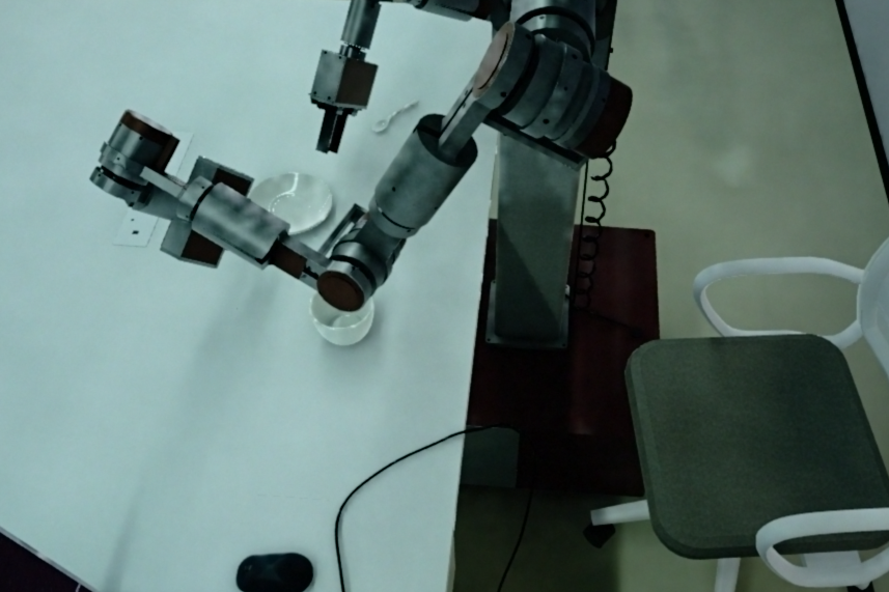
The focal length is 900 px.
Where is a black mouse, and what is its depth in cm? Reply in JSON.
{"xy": [284, 574], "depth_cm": 115.3}
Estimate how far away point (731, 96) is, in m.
2.960
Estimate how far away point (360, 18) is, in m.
1.519
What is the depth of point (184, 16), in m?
1.921
